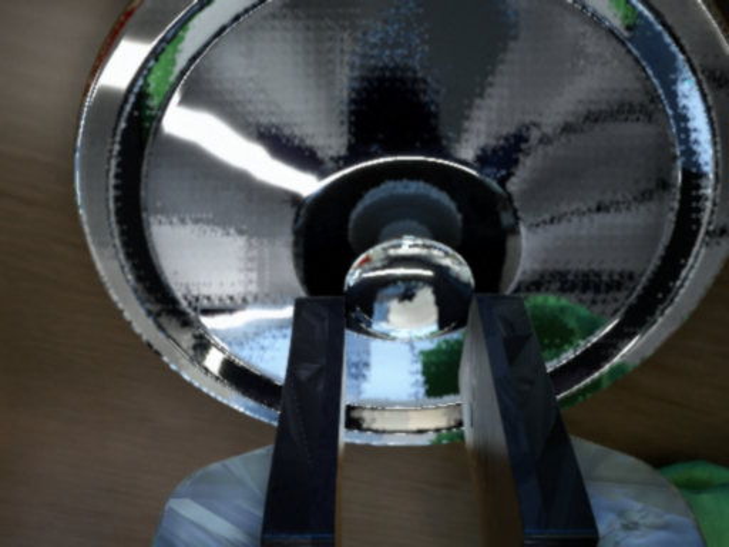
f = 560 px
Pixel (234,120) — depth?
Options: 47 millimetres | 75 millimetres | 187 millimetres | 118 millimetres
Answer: 75 millimetres
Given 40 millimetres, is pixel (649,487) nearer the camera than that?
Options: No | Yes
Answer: No
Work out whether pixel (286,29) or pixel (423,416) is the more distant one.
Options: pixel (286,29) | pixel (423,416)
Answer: pixel (423,416)
